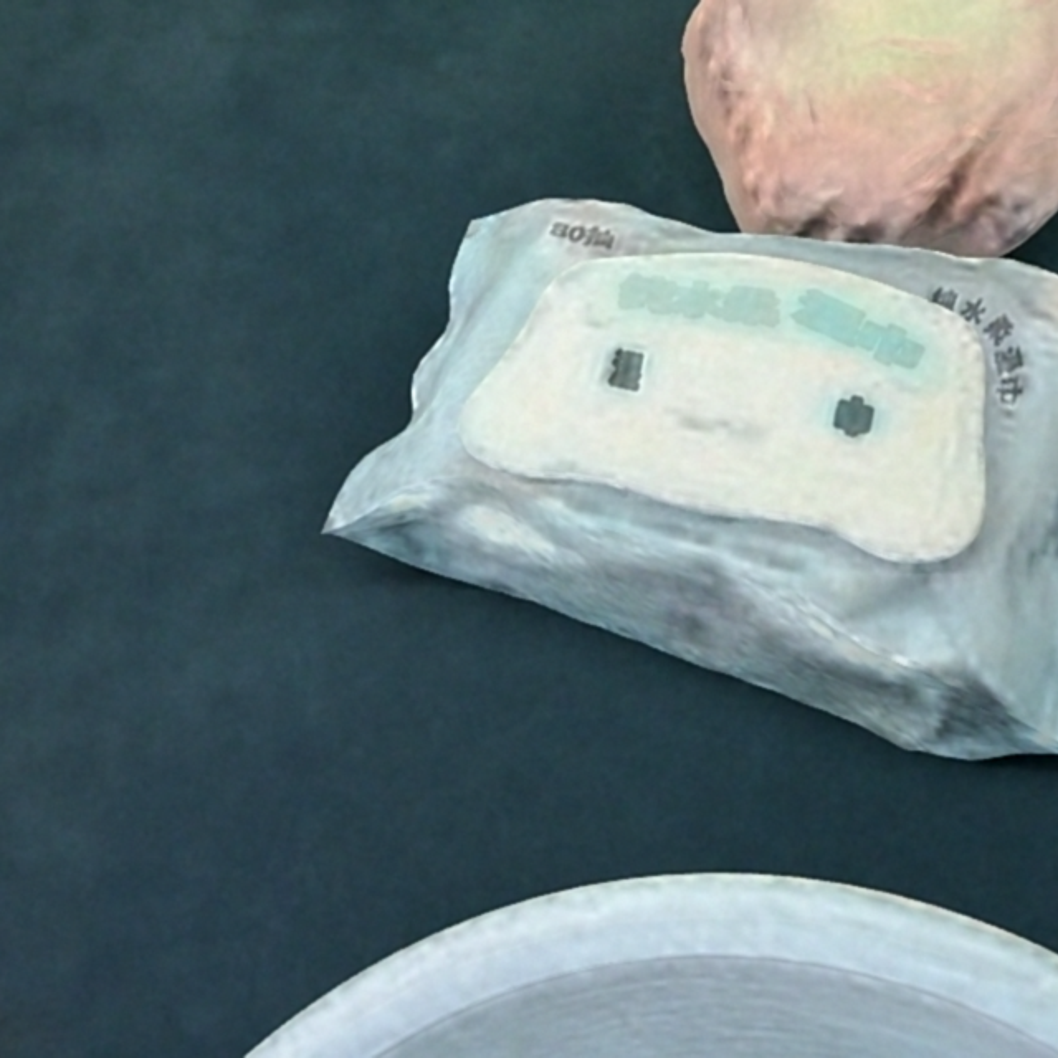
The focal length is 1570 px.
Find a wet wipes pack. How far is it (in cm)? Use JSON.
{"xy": [876, 519], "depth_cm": 34.3}
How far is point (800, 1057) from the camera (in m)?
0.304
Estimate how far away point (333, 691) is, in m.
0.413
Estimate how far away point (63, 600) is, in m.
0.442
